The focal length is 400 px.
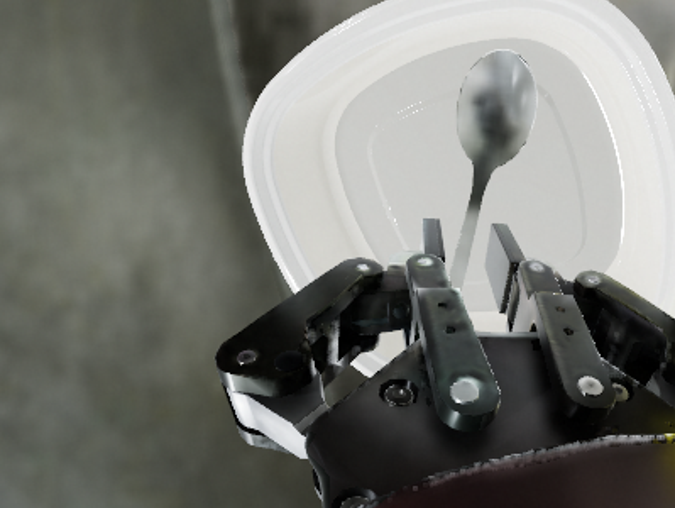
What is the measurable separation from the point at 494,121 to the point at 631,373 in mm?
110

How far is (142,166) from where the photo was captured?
0.157 m

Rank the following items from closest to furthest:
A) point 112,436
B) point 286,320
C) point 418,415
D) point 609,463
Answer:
1. point 609,463
2. point 418,415
3. point 286,320
4. point 112,436

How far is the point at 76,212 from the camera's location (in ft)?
0.427

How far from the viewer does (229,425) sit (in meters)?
0.210

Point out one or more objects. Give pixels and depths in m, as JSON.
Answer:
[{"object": "teaspoon", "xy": [494, 99], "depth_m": 0.144}]

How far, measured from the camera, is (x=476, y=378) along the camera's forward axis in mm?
70

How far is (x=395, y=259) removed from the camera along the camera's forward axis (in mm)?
134

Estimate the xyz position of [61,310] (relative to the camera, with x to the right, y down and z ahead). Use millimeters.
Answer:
(-105, 20, 125)

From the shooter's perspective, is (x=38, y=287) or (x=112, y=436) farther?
(x=112, y=436)

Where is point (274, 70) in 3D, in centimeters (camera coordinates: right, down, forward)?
(-3.4, -9.2, 18.5)

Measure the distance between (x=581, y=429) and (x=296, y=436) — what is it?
0.058 m

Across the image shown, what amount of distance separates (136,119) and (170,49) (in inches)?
1.52

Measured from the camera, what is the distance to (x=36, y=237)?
115 millimetres

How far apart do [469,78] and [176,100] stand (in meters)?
0.130

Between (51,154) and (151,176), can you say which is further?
(151,176)

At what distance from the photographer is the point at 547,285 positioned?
0.106m

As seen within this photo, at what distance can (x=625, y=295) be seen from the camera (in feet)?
0.319
